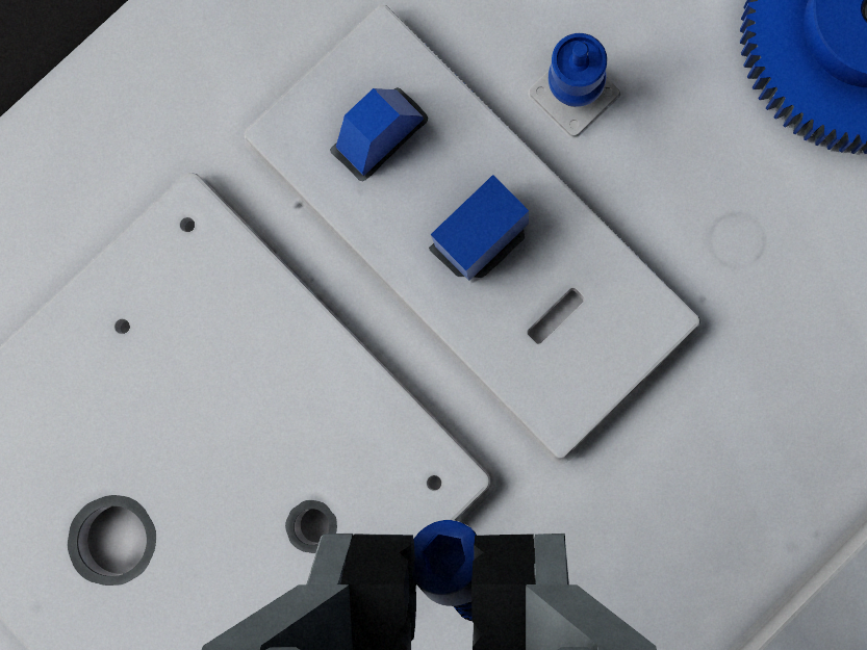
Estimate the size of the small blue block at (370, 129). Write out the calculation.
Physical size ≈ 2.1 cm
Opposite edges: (344, 156), (403, 97)
Size in pixels = √((403 - 344)² + (156 - 97)²) = 83 px
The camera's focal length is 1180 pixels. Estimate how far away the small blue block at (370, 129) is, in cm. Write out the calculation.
Distance = focal length × physical size / size in pixels = 1180 × 2.1 / 83 = 29.9 cm
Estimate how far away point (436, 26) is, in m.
0.311
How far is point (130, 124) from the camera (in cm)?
30.9
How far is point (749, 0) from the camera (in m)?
0.305
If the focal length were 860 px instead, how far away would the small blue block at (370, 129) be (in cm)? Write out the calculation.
Distance = focal length × physical size / size in pixels = 860 × 2.1 / 83 = 21.8 cm
